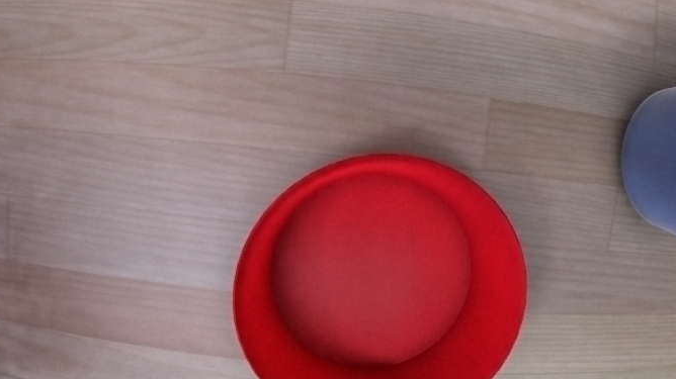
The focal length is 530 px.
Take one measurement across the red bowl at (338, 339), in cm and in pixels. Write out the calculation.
Physical size ~ 12.3 cm
Edge pixels: (232, 293), (527, 293)
Size in the image = 527 - 232 = 295 px
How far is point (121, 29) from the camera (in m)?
0.24
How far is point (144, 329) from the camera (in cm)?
25.4
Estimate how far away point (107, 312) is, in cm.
25.2
